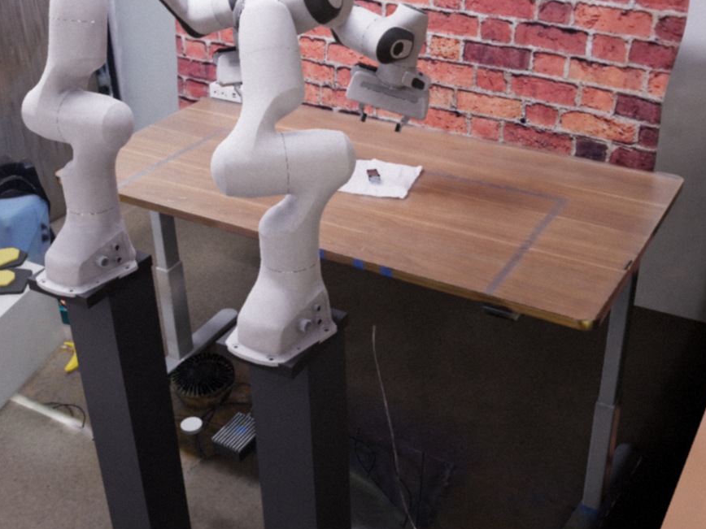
The image puts point (273, 515) at a depth of 2.02 m.
Point (622, 353) lies at roughly 2.27 m from the camera.
Measured from the camera, the floor fan at (187, 381) is 2.97 m away.
Point (584, 39) lies at a distance from the floor fan at (187, 381) of about 1.59 m.
The straight-line distance between point (392, 256) and point (521, 288) is 0.30 m.
Looking through the camera, point (602, 272) is about 1.97 m away.
